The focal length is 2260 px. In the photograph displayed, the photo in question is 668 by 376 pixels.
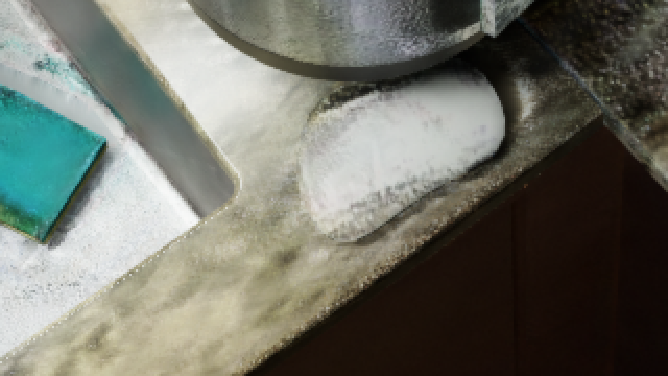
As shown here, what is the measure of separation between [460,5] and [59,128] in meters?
0.346

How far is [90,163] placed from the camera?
1426mm

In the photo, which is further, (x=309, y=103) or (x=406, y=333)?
(x=406, y=333)

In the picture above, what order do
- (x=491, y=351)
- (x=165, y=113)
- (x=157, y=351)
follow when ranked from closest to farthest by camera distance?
(x=157, y=351) < (x=165, y=113) < (x=491, y=351)

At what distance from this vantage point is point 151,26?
1307 mm

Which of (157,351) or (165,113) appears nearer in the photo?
(157,351)

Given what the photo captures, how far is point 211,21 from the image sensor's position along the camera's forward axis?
49.58 inches

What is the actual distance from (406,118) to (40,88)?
0.314 metres

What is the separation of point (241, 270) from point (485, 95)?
169mm

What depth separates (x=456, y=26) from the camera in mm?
1216

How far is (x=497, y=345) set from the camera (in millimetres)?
1564

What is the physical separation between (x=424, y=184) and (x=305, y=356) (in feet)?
0.549

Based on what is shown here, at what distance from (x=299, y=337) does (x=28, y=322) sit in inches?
9.75

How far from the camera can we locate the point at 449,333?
4.875 ft

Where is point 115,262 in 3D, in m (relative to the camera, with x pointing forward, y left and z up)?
(1.411, 0.136, -0.046)

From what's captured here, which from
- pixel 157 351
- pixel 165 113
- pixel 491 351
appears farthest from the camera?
pixel 491 351

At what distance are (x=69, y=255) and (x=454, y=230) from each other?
11.41 inches

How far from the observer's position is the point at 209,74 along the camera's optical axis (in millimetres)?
1291

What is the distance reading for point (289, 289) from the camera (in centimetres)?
122.9

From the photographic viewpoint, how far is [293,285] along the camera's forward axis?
4.034ft

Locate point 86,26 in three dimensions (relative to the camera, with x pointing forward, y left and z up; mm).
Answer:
(1407, 155, 101)

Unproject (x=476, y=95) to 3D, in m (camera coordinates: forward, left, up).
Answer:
(1.265, -0.080, 0.052)

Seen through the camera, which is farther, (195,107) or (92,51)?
(92,51)
